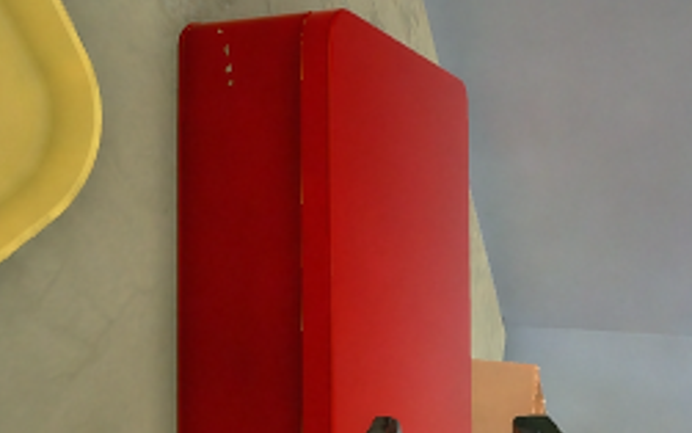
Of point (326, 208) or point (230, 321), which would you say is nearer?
point (326, 208)

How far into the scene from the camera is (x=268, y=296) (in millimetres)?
216

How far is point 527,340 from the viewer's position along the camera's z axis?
2.995ft

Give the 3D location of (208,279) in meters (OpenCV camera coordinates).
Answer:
(-0.049, 0.023, 0.227)

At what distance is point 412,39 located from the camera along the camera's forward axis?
47.1cm

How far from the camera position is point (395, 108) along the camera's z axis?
0.820ft

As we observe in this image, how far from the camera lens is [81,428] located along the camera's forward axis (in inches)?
7.88

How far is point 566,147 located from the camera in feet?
2.049

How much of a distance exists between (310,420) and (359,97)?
11.6 cm

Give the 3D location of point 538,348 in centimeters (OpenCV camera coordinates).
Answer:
(31.3, 20.9, 89.7)

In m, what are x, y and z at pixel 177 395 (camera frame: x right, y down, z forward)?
(-0.061, 0.066, 0.236)

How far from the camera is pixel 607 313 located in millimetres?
838

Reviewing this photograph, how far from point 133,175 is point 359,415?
0.392 feet

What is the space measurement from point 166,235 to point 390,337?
0.325 feet

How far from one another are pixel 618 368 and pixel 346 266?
2.547 feet

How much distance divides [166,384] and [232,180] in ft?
0.264

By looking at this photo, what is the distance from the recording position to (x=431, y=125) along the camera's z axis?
29.8cm

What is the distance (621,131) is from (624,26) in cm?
13.1

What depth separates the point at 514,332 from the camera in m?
0.931
